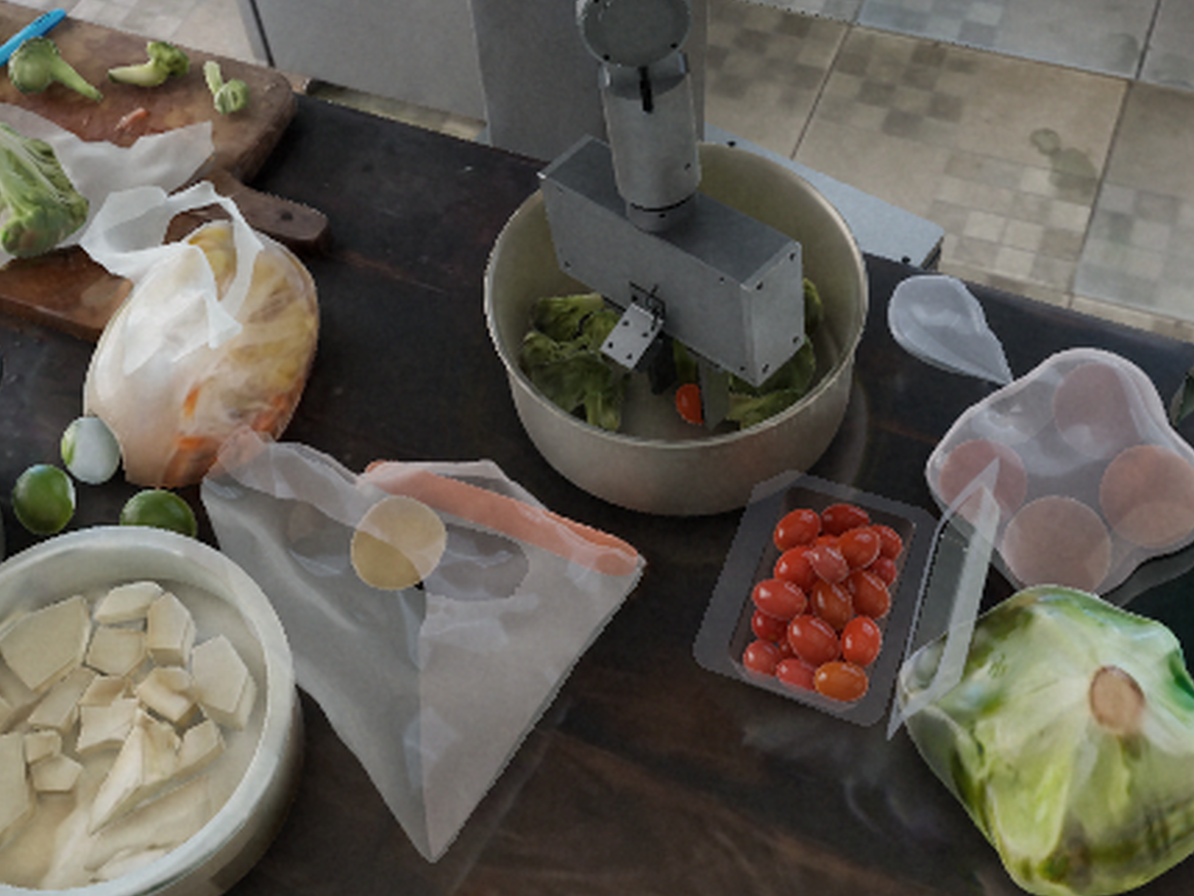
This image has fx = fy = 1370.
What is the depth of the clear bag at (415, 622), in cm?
80.3
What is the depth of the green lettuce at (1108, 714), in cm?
72.1
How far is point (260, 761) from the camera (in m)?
0.731
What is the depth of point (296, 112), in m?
1.129
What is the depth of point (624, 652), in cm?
84.8
